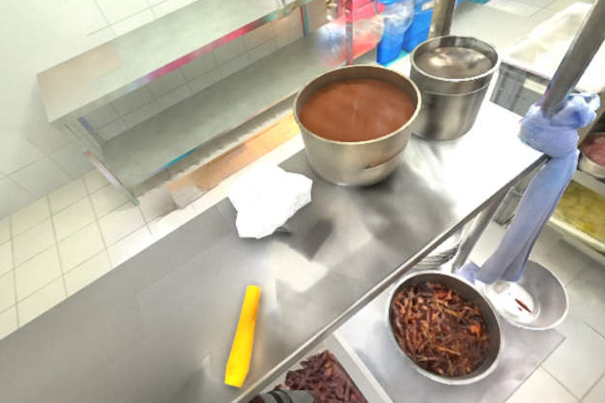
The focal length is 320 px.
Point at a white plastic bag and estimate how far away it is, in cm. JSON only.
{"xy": [265, 211], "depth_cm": 43.5}
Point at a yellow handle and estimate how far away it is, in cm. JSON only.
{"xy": [242, 366], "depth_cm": 34.1}
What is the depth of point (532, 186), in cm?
51.2
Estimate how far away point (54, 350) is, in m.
0.411
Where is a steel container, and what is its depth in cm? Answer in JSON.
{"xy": [453, 104], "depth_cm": 44.8}
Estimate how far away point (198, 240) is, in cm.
47.5
